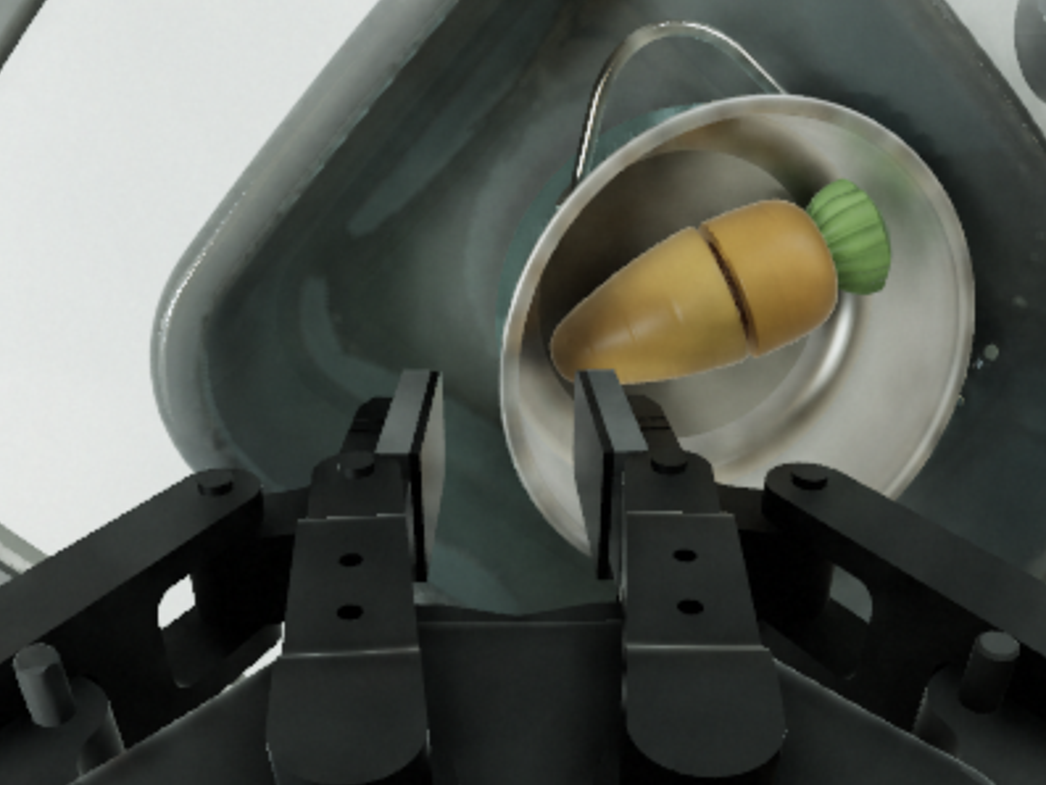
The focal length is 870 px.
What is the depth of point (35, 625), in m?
0.077
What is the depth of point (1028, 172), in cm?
18.0
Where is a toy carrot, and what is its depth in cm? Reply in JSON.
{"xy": [641, 317], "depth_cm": 20.7}
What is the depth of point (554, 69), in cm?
21.9
